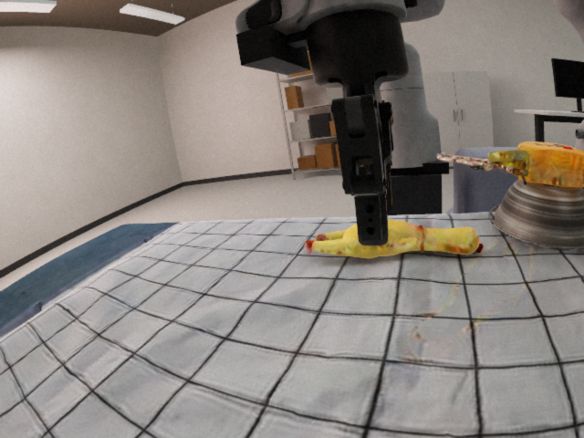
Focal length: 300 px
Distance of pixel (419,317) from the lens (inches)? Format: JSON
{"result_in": 6.1}
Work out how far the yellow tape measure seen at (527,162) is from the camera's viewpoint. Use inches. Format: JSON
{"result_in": 7.6}
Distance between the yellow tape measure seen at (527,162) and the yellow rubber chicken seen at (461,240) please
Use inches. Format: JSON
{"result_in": 3.7}
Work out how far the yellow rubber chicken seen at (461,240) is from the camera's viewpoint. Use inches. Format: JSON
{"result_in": 8.0}
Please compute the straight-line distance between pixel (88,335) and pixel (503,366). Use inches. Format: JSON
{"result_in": 10.5}
